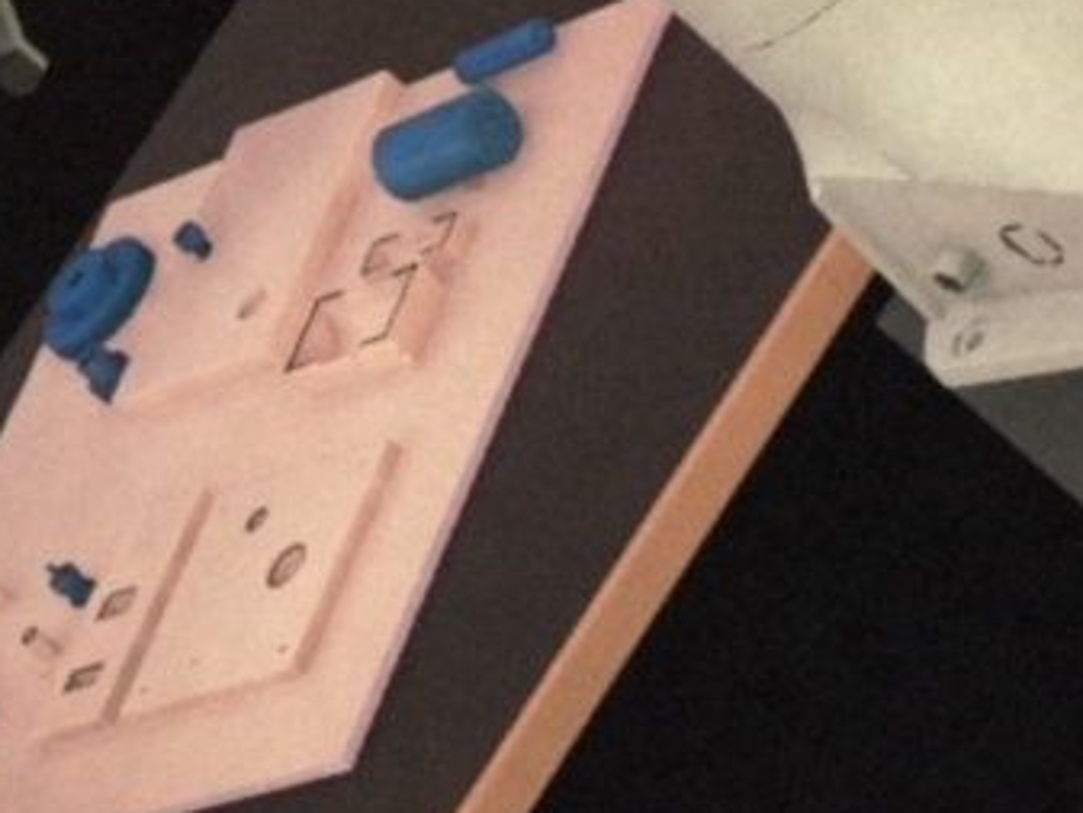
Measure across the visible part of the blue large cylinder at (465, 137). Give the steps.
Actual size ≈ 6.5 cm
Edges: (376, 174), (516, 116)
Apparent size = √((516 − 376)² + (174 − 116)²) = 152 px
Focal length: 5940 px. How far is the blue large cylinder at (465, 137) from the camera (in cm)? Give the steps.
Depth = focal length × actual size / apparent size = 5940 × 6.5 / 152 = 254.0 cm
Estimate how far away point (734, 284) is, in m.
2.211
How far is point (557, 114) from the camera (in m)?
2.393
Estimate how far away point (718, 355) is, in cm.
218.8
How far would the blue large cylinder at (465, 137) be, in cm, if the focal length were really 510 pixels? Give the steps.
Depth = focal length × actual size / apparent size = 510 × 6.5 / 152 = 21.8 cm
